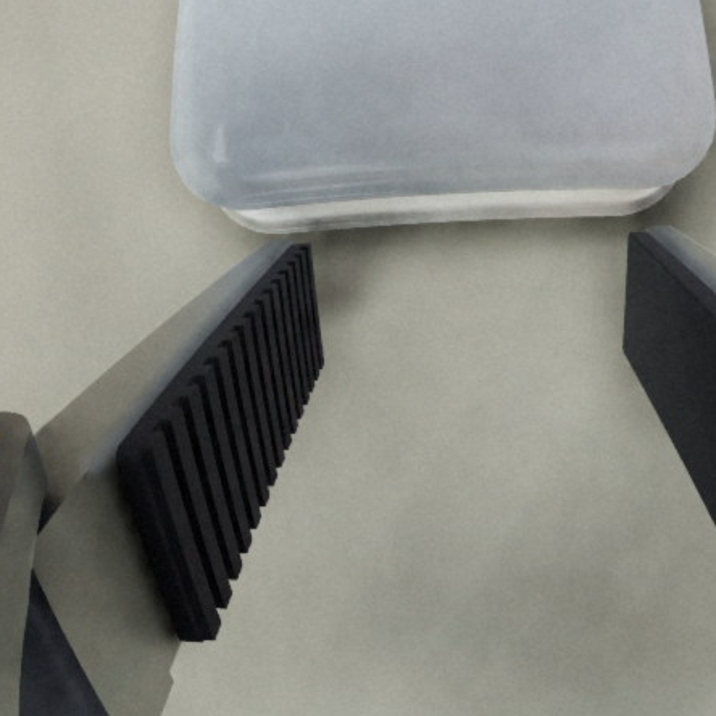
The actual distance between the spot at column 389, row 29 and the white box at column 336, row 65 is close to 1.0 cm.
The white box at column 336, row 65 is at a depth of 9.9 cm.
Looking through the camera, the spot at column 663, row 128 is about 9.2 cm away.
For the spot at column 624, row 41 versus the spot at column 21, row 18, closer to the camera is the spot at column 624, row 41.
